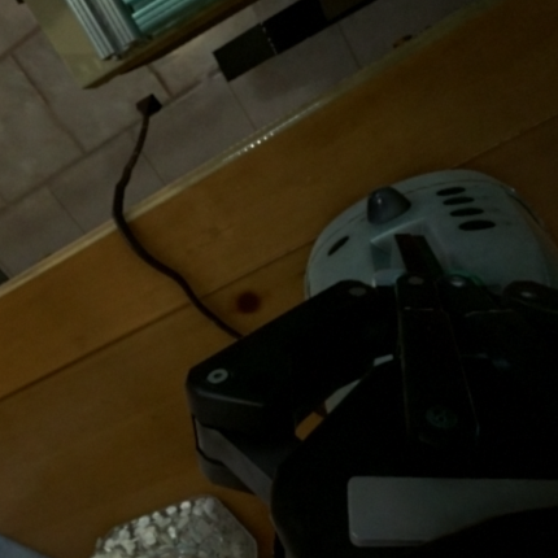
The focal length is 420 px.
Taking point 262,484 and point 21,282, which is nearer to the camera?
point 262,484

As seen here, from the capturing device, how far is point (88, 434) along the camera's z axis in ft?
1.44

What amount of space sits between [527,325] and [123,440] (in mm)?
423

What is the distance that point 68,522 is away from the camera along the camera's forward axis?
1.659 feet

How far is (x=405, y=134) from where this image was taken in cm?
27.0

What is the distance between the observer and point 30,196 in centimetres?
133.4

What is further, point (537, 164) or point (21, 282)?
point (21, 282)

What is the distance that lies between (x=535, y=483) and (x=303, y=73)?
114.4 centimetres

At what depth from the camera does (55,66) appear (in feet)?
3.76

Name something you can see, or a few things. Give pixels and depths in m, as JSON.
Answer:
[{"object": "power cord", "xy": [145, 109], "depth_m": 0.493}]

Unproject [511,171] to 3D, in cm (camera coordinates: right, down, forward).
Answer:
(16.1, -7.4, 27.1)

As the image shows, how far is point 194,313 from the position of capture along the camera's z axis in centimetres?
35.8

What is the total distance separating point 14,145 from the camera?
126.7 cm

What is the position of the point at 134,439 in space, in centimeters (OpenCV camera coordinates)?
(-13.5, 15.1, 43.4)

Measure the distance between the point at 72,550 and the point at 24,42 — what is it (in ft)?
3.91

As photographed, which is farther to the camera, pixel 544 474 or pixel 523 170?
pixel 523 170

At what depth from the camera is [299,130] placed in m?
0.28

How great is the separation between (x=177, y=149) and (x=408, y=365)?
122.0 centimetres
